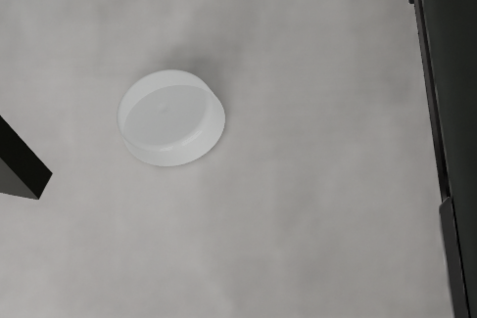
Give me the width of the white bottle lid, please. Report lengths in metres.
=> Maybe 0.027 meters.
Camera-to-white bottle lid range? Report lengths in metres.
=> The white bottle lid sits about 0.416 meters away.
